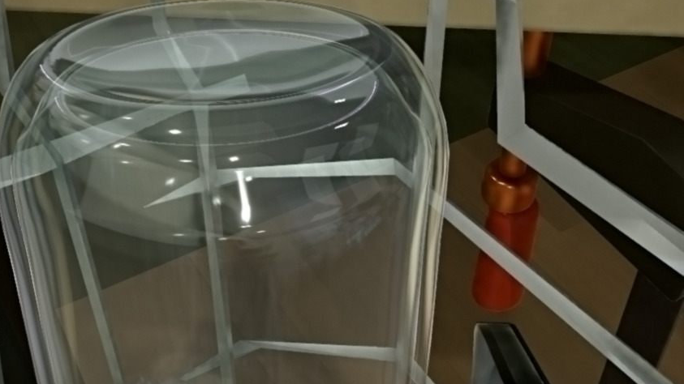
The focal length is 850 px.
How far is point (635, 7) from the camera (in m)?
0.219
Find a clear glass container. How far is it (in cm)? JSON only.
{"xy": [281, 135], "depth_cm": 11.2}
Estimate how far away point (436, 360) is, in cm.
100.9
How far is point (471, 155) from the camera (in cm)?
125.8
